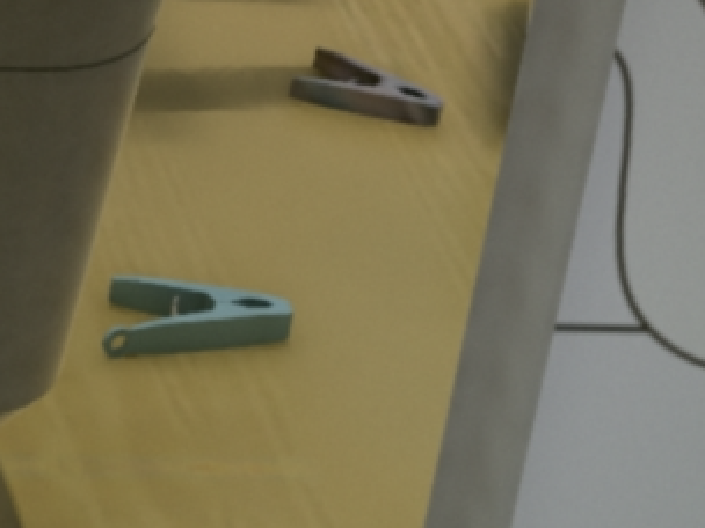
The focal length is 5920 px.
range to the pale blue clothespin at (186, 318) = 1.99 metres
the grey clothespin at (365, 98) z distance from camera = 2.16 metres
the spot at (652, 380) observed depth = 1.27 metres
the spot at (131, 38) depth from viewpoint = 1.67 metres
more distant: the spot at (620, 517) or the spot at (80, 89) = the spot at (80, 89)
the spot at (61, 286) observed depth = 1.71 metres
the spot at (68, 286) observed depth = 1.71 metres
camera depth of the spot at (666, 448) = 1.28 metres
